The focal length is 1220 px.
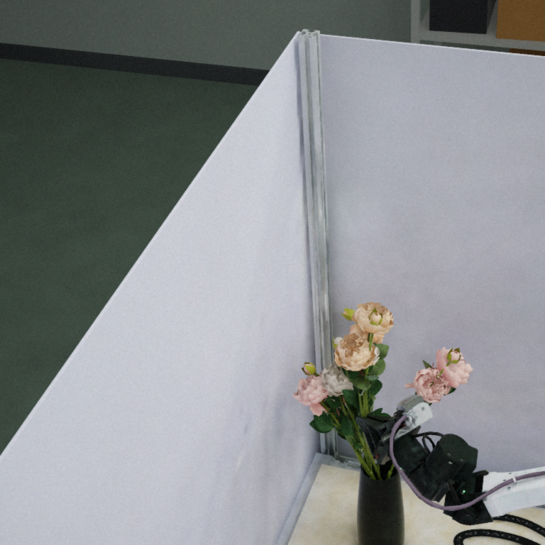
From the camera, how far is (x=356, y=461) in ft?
8.60

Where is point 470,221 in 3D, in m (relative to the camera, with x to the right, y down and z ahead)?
(0.355, -0.093, 2.196)

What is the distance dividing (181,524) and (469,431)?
0.83 metres

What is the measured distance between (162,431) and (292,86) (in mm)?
667

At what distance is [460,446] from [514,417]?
443mm

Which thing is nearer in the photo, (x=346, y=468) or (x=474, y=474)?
(x=474, y=474)

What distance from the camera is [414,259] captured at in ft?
7.51

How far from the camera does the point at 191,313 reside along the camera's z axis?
179.7 centimetres

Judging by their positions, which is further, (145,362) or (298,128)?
(298,128)

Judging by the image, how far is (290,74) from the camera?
6.787ft

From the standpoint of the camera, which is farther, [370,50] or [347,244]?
[347,244]

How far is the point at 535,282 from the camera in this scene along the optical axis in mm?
2229

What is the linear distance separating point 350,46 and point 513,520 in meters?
1.02

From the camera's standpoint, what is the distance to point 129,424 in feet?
5.37

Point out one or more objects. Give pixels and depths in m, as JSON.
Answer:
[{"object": "peach peony spray", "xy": [351, 346], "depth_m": 2.103}, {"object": "pink flowers", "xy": [321, 404], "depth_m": 2.274}, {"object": "pink peony spray", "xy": [426, 382], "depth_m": 2.209}]

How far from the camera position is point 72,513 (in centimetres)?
151.0

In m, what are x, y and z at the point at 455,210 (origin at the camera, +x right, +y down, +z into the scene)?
(0.329, -0.111, 2.192)

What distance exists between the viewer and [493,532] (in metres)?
2.42
